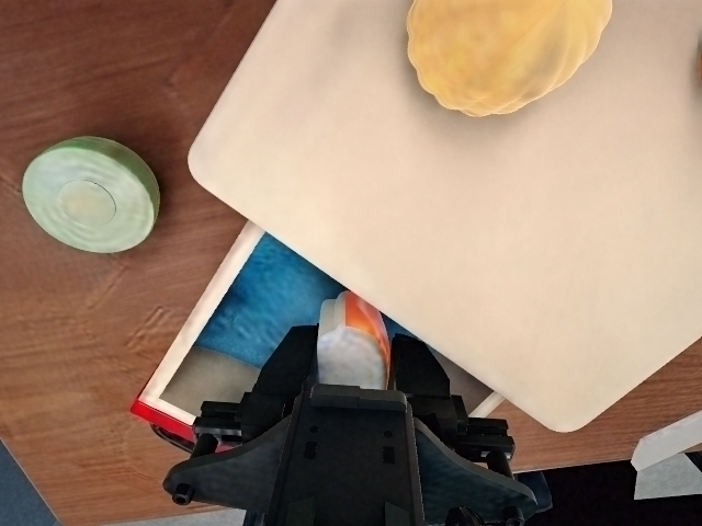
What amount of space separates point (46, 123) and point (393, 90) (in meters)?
0.19

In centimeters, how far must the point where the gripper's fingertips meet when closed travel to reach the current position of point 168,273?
12.0

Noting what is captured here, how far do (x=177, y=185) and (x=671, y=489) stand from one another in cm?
164.8

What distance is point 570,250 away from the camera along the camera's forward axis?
0.356 feet

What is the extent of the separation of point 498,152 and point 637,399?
243mm

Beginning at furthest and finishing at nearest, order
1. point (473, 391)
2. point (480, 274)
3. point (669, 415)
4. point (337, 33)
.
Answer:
1. point (669, 415)
2. point (473, 391)
3. point (480, 274)
4. point (337, 33)

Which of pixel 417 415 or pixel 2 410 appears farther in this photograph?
pixel 2 410

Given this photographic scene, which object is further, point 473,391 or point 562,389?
point 473,391

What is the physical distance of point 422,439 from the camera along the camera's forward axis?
98 mm

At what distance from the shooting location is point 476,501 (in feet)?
0.35

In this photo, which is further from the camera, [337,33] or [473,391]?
[473,391]

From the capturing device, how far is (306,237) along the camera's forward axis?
0.11 m

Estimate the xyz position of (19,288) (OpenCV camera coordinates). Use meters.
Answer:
(-0.187, 0.015, 0.229)

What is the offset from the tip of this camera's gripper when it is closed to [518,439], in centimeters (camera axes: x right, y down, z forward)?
(11.1, 8.3, 10.3)

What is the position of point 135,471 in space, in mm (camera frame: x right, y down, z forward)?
(-152, 147, 286)

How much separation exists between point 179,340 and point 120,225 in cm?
7.6

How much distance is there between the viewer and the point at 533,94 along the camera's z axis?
0.234 feet

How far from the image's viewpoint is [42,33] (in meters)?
0.18

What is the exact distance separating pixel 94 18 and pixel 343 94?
0.15 metres

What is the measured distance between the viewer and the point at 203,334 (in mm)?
179

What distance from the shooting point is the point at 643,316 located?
11.6 cm

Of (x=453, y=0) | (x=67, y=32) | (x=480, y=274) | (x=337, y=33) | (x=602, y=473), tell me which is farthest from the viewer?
(x=602, y=473)

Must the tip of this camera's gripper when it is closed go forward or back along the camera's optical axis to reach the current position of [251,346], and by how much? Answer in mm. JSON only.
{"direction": "forward", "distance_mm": 20}

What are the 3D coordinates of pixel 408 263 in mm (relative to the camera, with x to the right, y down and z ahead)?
(16, 0, 110)

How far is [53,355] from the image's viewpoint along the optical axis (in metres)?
0.25

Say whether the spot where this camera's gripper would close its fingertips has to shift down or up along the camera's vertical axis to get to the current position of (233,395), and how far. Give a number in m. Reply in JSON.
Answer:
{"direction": "down", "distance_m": 0.021}

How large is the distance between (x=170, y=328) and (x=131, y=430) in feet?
0.29
